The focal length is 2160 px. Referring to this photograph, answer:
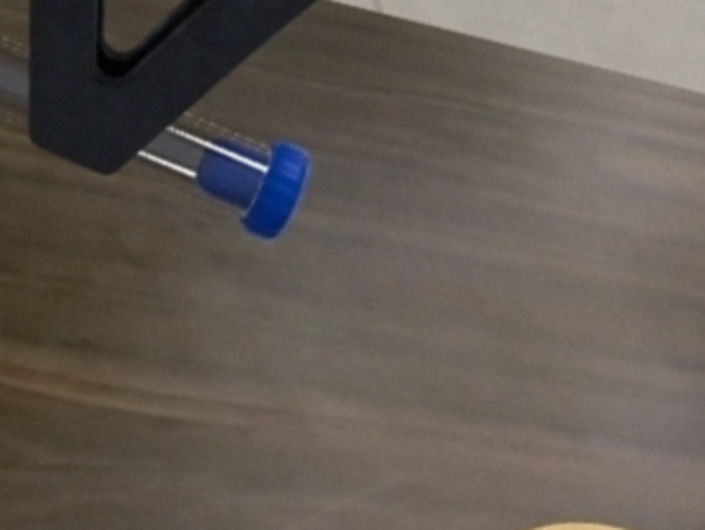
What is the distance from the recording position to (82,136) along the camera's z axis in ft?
1.104

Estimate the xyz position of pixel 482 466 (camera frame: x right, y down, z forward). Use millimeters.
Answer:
(41, 63, 676)

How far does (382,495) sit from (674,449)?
0.125 m

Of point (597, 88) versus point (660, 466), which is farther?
point (597, 88)

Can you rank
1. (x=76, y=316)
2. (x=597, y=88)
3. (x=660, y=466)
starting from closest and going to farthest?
1. (x=76, y=316)
2. (x=660, y=466)
3. (x=597, y=88)

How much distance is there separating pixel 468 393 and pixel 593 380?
5.5 cm

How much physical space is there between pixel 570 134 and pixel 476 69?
0.146 feet

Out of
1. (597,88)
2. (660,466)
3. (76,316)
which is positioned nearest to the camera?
(76,316)

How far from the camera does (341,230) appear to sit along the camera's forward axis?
0.732 metres

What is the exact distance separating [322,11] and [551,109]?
98 mm

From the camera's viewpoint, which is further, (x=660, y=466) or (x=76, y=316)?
(x=660, y=466)

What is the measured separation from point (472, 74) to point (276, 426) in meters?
0.236

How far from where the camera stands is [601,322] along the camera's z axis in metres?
0.758

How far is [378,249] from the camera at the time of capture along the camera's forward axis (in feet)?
2.405

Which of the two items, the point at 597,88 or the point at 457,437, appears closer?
the point at 457,437

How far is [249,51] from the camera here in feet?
1.077

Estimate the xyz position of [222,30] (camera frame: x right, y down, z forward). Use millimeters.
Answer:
(-20, -35, 326)

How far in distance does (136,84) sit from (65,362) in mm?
308

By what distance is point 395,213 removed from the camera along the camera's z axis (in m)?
0.752

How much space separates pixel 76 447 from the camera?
60.8 centimetres

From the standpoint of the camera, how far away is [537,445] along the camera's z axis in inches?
27.34

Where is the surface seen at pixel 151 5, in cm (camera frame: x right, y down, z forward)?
(-7.3, -9.4, 78.0)

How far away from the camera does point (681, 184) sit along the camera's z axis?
2.775 feet
